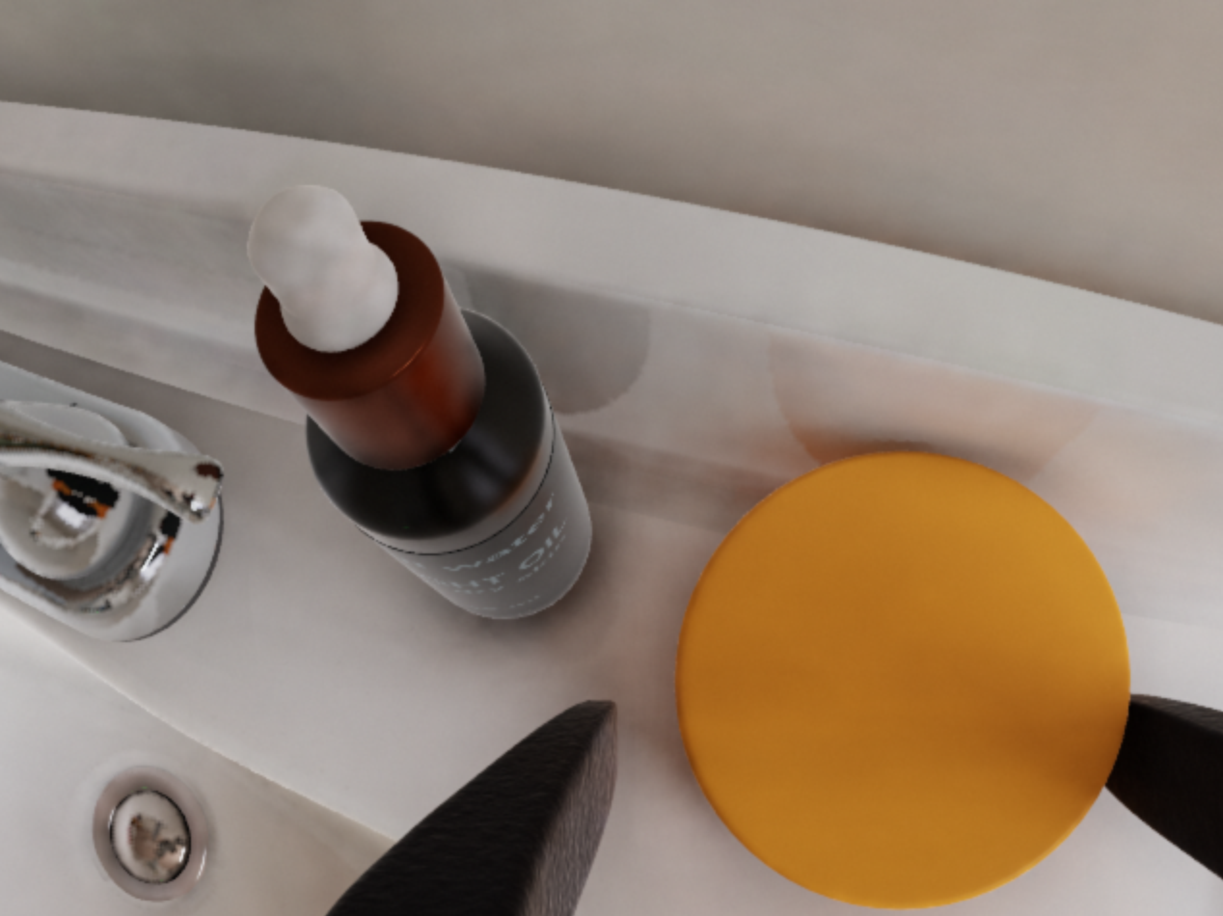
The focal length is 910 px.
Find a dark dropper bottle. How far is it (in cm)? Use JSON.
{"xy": [512, 475], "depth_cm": 11.7}
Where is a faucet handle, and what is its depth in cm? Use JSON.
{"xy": [41, 461], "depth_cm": 11.2}
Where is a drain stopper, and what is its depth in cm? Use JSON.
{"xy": [149, 830], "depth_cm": 26.1}
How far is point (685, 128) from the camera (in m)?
0.140
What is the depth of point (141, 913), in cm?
24.9
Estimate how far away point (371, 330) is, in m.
0.090
